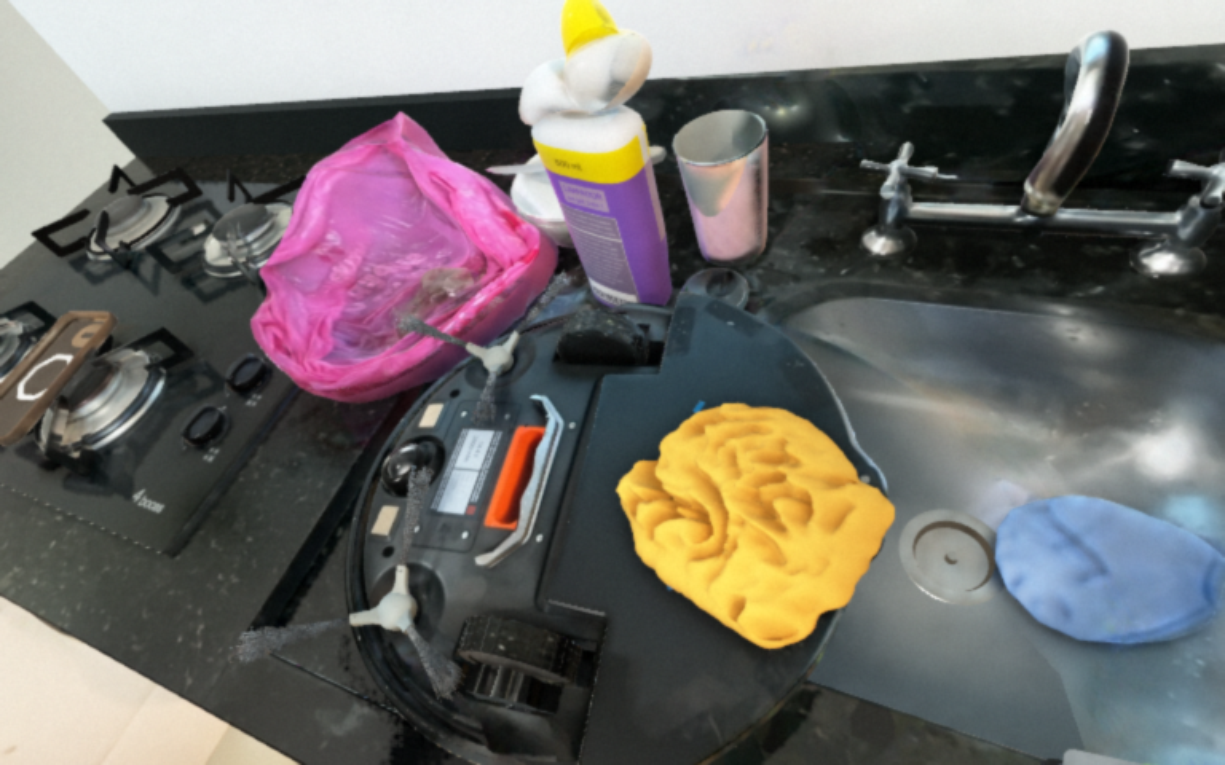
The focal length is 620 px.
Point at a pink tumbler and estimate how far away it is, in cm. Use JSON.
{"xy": [737, 179], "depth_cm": 50.4}
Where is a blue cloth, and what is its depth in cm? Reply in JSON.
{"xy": [1133, 563], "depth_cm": 47.2}
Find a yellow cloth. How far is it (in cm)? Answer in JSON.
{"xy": [766, 513], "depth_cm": 34.3}
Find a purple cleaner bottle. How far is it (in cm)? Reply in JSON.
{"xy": [582, 107], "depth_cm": 43.2}
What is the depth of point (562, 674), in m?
0.323
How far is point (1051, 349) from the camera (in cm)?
52.4
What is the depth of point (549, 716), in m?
0.325
